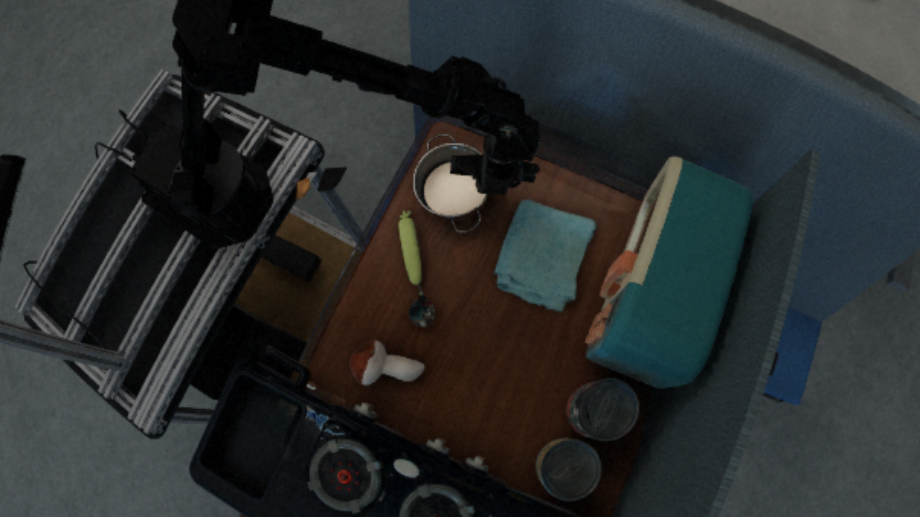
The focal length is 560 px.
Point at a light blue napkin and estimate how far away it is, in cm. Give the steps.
Position in the image: (536, 269)
Endpoints: (529, 301), (558, 209)
Size in the image = √((558 − 529)² + (301 − 209)²) = 96 px
Physical size ≈ 12.1 cm
Depth = focal length × physical size / size in the image = 560 × 12.1 / 96 = 70.6 cm
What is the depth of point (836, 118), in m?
0.543
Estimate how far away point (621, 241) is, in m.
0.692
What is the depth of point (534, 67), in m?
0.699
